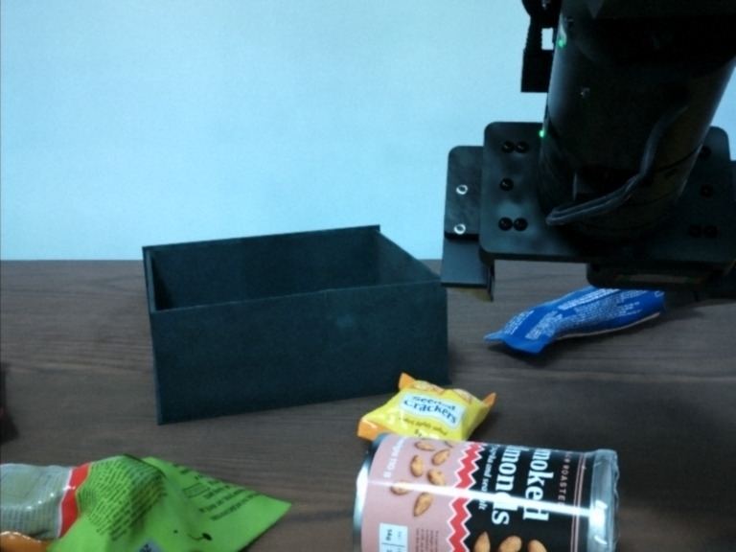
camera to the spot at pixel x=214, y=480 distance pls Roughly 456 mm from the viewpoint.
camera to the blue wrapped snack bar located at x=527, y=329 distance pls Roughly 658 mm from the viewpoint.
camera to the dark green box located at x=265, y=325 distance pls Roughly 568 mm from the viewpoint.
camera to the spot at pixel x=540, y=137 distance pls Roughly 376 mm from the viewpoint.
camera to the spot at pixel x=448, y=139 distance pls Roughly 950 mm from the viewpoint.
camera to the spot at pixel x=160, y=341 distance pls Roughly 551 mm from the viewpoint.
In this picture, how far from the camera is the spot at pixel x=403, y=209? 978 mm or so.
